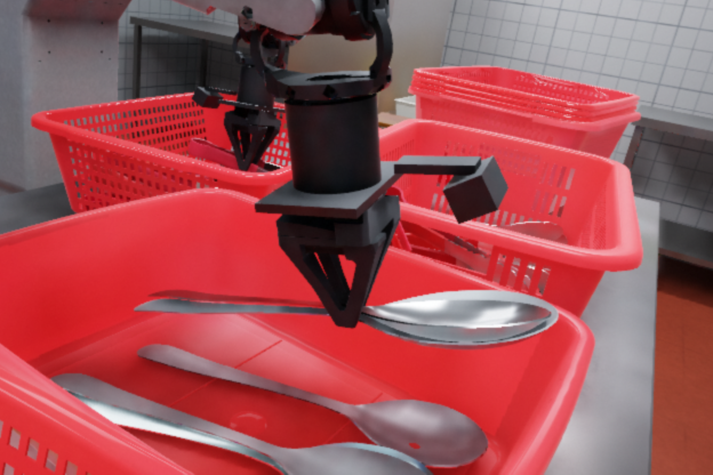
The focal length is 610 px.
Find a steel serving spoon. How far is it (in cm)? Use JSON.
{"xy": [446, 328], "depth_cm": 35.9}
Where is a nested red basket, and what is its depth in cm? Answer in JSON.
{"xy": [504, 81], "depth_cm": 142.5}
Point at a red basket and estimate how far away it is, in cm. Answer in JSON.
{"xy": [214, 129], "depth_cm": 108.1}
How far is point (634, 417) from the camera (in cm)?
54.7
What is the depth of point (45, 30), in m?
0.89
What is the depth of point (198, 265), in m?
0.62
